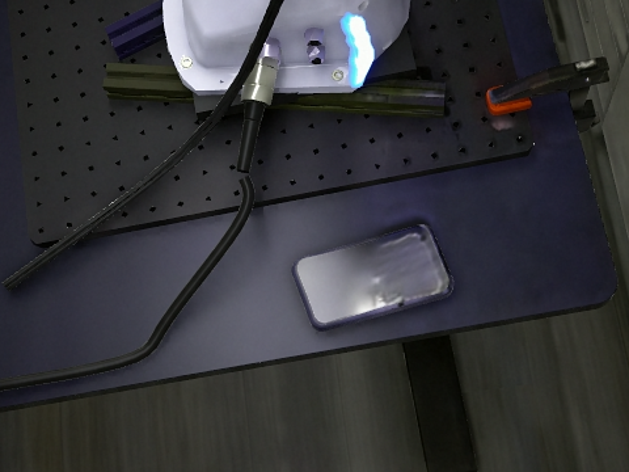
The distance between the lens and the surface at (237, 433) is one hundred ninety-one centimetres.
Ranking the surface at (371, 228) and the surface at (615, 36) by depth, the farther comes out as the surface at (615, 36).
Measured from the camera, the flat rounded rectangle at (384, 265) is one hundred three centimetres away.
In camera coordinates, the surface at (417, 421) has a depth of one hundred eighty-four centimetres.
